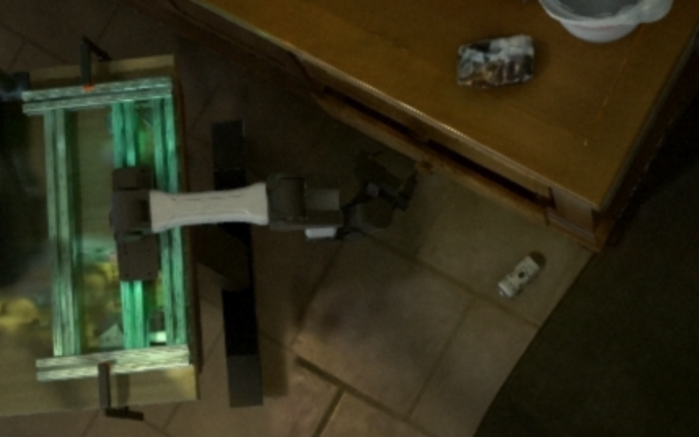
Estimate the distance from the camera to the white cylindrical container @ x=505, y=287.
=> 3.91 meters
What's the distance from my viewpoint to the crumpled wrapper @ x=492, y=64?
=> 3.09 meters
closest to cam between the surface at x=650, y=62 and the surface at x=577, y=233?
=> The surface at x=650, y=62
how far is it the crumpled wrapper @ x=492, y=64 to the surface at x=577, y=233
=> 0.86 meters
